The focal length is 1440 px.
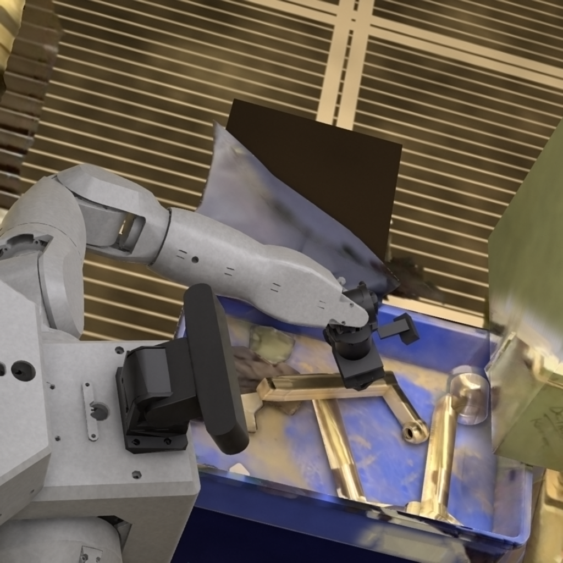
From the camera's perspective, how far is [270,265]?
2.08 meters

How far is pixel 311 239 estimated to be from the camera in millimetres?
2434

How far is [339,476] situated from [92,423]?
0.95 meters

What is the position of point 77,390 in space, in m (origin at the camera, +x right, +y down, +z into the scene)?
(-0.204, 0.109, 1.442)

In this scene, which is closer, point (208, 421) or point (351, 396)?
point (208, 421)

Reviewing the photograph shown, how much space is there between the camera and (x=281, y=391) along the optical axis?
2.31m

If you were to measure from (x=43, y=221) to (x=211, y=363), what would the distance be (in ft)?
1.50

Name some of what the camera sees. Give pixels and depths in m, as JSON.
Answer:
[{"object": "l-shaped bar", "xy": [413, 427], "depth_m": 2.394}]

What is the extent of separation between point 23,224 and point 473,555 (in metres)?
0.94

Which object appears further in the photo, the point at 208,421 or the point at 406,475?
the point at 406,475

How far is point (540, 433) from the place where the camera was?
86.27 inches

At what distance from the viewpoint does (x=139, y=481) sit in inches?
54.96

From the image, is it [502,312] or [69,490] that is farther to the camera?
[502,312]

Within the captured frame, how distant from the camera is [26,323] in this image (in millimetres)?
1386

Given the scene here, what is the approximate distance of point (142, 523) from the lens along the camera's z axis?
1441 millimetres

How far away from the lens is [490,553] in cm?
223.6

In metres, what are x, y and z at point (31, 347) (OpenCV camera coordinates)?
(-0.239, 0.063, 1.371)

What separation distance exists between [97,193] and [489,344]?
0.80 meters
